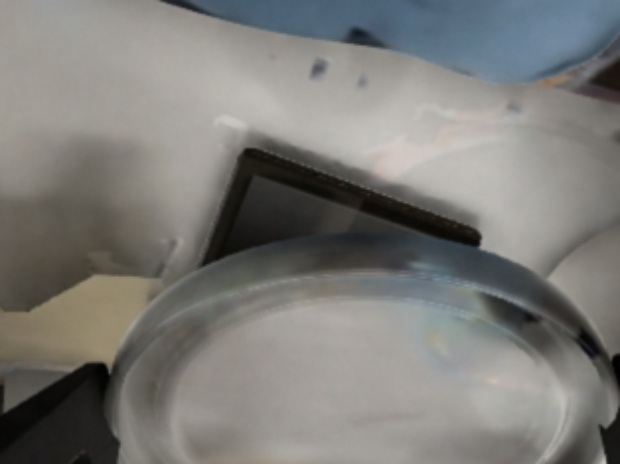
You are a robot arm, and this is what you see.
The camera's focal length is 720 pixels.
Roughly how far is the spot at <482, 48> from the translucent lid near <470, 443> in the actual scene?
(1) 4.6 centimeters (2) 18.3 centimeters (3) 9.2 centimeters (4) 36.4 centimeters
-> 3
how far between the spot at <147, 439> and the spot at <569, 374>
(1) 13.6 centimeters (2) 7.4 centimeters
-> 2
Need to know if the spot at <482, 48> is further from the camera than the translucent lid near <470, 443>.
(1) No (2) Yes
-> 2
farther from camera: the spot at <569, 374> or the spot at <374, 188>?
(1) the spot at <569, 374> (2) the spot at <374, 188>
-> 2
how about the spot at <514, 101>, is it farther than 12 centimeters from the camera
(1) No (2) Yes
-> 2
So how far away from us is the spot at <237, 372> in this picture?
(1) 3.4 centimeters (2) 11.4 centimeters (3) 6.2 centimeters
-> 2
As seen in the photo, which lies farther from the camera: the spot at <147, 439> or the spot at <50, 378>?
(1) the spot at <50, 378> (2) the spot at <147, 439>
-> 1
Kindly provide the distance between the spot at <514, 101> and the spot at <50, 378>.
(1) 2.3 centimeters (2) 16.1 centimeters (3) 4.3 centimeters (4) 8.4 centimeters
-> 2
